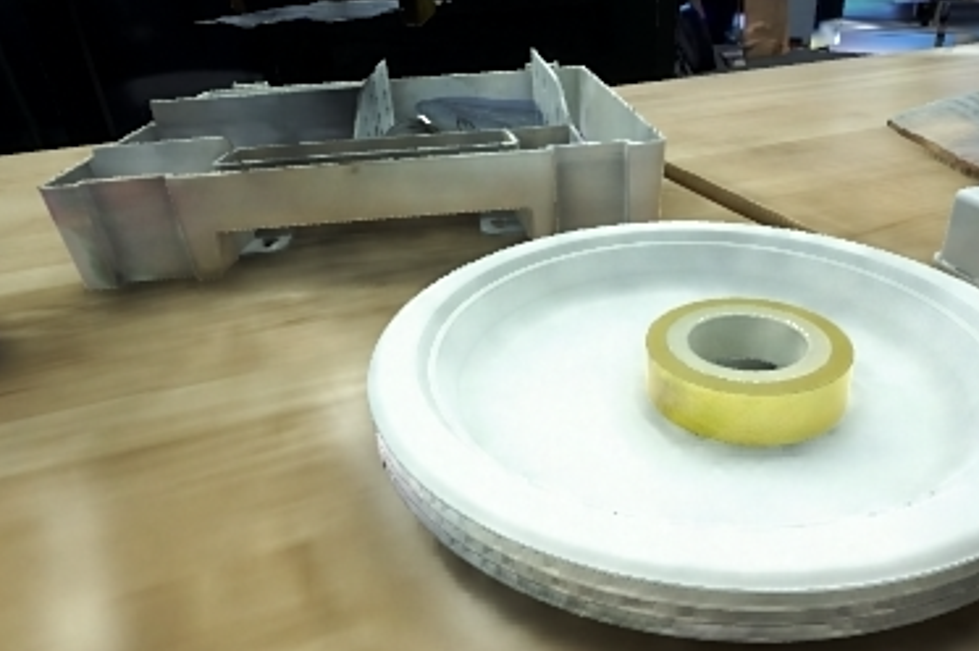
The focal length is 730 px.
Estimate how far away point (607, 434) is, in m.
0.159
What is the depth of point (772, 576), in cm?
10.4
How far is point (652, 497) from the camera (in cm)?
14.1
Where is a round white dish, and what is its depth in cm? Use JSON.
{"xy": [494, 434], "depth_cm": 16.1}
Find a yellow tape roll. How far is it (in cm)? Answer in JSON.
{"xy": [817, 339], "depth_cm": 16.3}
